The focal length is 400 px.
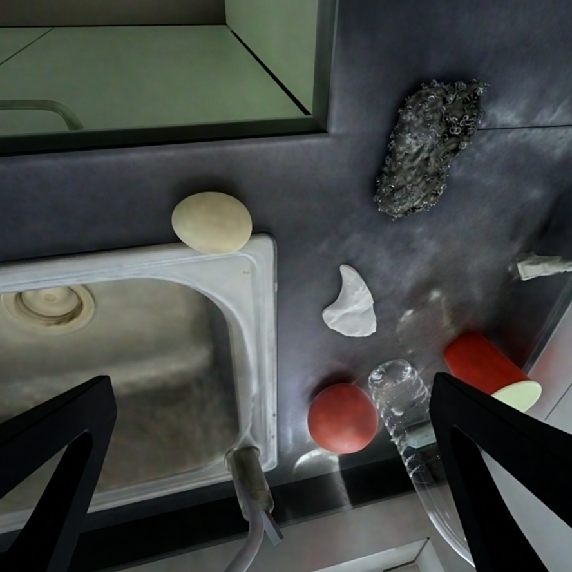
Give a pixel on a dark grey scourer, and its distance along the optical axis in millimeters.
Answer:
(451,117), 272 millimeters

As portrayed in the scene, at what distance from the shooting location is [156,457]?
0.537 metres

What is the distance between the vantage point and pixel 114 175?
26.9cm

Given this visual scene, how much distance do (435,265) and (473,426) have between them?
1.070 ft

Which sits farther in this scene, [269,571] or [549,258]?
[269,571]

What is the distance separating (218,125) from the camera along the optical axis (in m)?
0.289

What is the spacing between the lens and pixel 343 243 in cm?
35.1

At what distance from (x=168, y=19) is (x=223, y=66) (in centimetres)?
48.0

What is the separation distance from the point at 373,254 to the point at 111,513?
0.490 m

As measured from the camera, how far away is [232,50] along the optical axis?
0.602 metres

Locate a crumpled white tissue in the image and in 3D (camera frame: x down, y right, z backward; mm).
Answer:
(357, 318), at (31, 70, -391)

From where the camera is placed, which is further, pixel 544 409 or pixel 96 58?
pixel 96 58

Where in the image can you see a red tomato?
(338,431)

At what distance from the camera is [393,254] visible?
374 millimetres

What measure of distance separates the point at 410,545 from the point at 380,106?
1.915ft

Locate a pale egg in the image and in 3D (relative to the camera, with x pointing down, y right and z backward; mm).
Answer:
(220, 215), at (-46, -43, -264)

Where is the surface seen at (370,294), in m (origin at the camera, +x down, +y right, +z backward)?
(0.008, 0.079, -0.377)

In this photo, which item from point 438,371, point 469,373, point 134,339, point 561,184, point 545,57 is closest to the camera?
point 545,57

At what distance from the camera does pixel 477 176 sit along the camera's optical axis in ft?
1.114

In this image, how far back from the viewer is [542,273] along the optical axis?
0.384 metres

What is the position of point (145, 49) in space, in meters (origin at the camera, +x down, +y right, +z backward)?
(-0.351, -0.209, -0.594)
